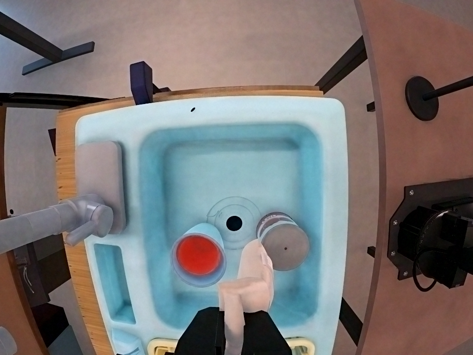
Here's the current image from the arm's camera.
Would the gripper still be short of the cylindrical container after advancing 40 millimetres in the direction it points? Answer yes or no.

yes

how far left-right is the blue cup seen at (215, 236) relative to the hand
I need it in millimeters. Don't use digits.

eighteen millimetres left

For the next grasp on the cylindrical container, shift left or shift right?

right

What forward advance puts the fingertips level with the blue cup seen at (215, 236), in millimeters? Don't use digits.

one hundred millimetres

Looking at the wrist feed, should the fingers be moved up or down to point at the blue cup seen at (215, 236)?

up

